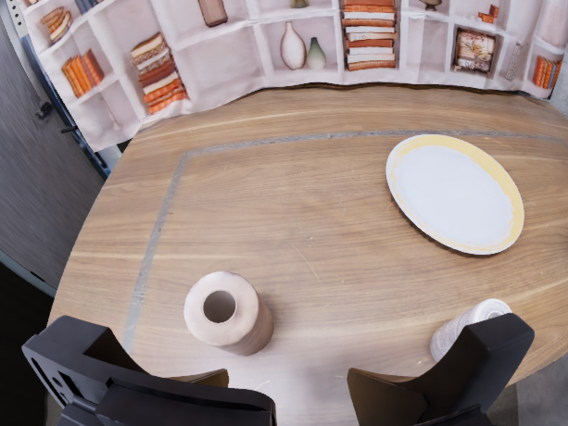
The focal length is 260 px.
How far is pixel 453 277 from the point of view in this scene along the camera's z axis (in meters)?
0.272

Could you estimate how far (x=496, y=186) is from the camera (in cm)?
34.4

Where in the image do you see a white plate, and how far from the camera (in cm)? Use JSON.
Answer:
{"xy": [427, 187], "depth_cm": 36.3}

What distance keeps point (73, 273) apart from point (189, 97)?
48.5cm

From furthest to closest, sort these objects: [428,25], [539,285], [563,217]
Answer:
[428,25]
[563,217]
[539,285]

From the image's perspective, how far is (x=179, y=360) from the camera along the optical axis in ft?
0.835

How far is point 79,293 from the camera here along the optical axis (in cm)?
32.2

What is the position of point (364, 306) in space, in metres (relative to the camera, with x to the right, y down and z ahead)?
(0.094, 0.108, 0.273)

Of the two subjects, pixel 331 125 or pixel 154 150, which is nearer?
pixel 331 125

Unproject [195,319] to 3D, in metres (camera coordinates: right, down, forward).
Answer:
(-0.078, 0.094, 0.203)

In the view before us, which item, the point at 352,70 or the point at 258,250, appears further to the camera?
the point at 352,70

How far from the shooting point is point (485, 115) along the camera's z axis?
0.482m

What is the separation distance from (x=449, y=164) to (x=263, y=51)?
487mm

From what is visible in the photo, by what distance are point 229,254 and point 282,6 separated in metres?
0.529

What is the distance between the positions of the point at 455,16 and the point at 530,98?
0.488 meters

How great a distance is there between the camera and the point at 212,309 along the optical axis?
23.0cm

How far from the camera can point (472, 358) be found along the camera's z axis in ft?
0.130

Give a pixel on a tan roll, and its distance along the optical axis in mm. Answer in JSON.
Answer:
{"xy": [217, 299], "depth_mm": 231}

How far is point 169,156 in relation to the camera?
0.504 metres
